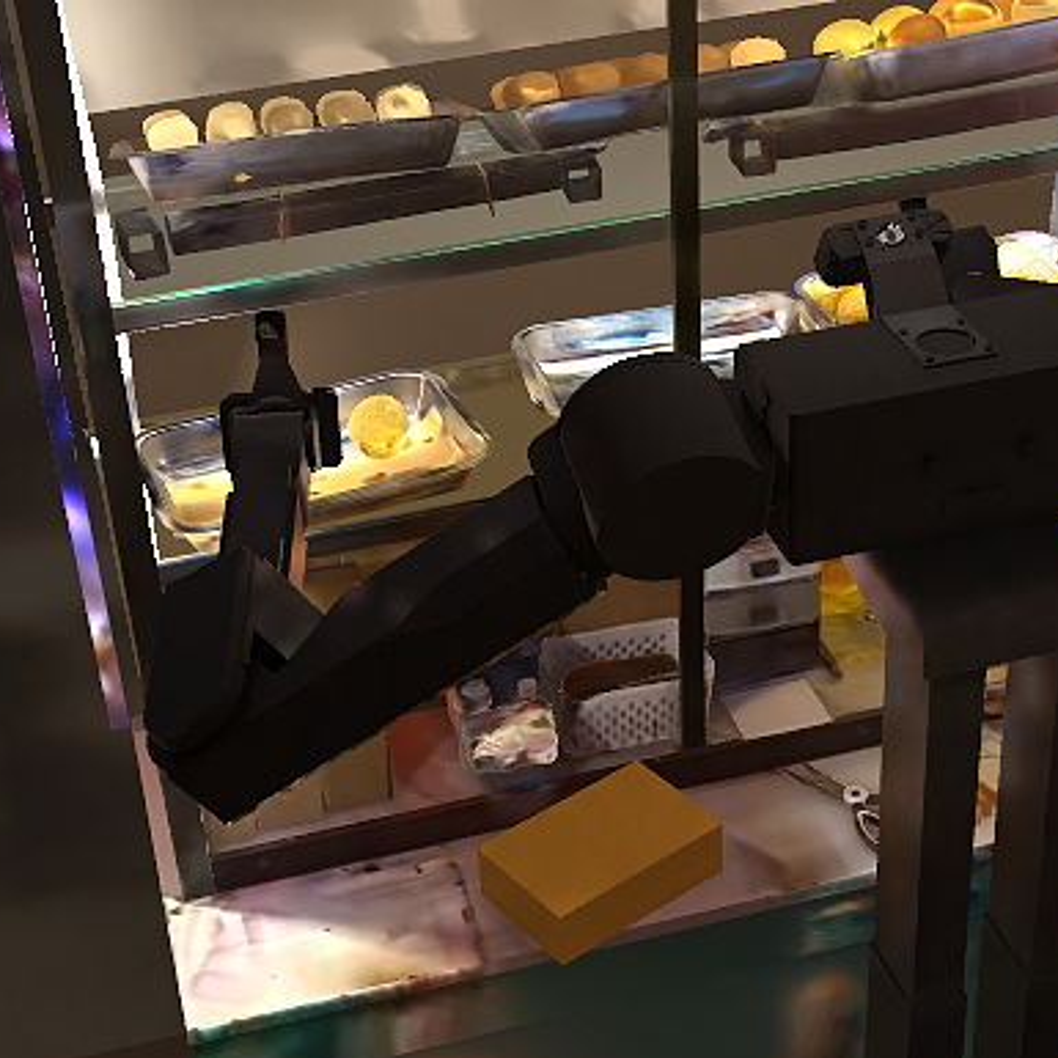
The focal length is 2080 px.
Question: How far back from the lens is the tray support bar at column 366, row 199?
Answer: 5.8 feet

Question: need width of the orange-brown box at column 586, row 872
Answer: 0.5 feet

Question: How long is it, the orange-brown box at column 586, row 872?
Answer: 0.7 feet

